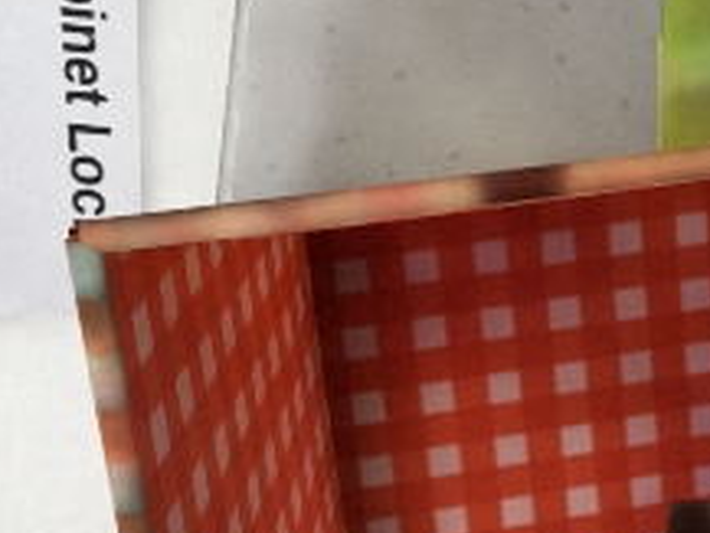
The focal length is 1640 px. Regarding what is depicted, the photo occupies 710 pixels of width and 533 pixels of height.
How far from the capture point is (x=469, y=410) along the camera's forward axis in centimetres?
25.9

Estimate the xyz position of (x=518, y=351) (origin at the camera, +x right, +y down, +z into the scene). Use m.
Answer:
(0.026, 0.013, 0.257)

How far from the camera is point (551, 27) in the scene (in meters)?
0.25

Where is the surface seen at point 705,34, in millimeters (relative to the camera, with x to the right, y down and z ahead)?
(31, -21, 146)

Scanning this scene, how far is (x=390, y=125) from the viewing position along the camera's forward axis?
0.25 metres

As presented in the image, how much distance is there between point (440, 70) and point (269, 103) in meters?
0.03

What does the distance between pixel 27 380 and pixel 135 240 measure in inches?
11.30

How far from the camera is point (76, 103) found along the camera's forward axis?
1.337ft

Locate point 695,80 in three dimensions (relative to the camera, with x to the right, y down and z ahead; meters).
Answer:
(0.031, -0.017, 0.148)

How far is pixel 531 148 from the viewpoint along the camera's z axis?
0.25 meters

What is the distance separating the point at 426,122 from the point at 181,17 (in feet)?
0.55

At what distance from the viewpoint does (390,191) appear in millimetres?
148

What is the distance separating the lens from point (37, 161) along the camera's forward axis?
41.1 cm

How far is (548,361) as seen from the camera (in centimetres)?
25.8

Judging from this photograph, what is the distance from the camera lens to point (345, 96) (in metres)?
0.25
